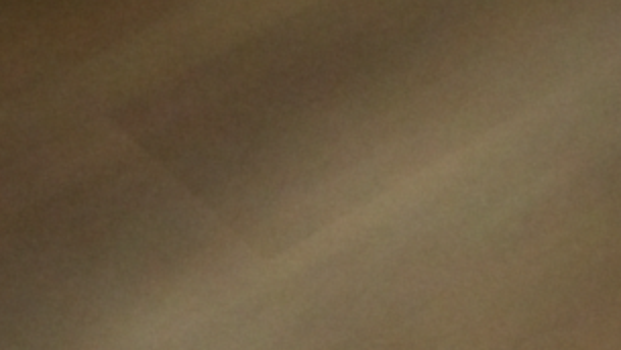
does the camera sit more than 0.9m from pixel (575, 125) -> yep
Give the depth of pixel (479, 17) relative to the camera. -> about 2.11m
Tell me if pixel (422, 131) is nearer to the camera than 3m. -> yep
